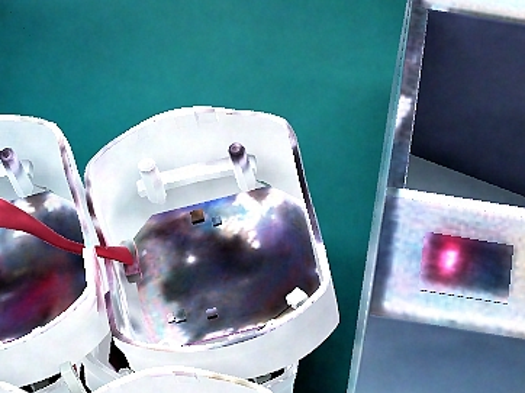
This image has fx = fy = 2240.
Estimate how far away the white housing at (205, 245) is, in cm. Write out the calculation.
True span ≈ 6.6 cm
Edges: (104, 265), (317, 223)
Span in the image = √((317 - 104)² + (265 - 223)²) = 217 px
Depth = focal length · true span / span in the image = 2240 · 6.6 / 217 = 68.1 cm
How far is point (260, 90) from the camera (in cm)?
77.9
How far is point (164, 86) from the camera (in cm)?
77.6
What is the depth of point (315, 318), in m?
0.659
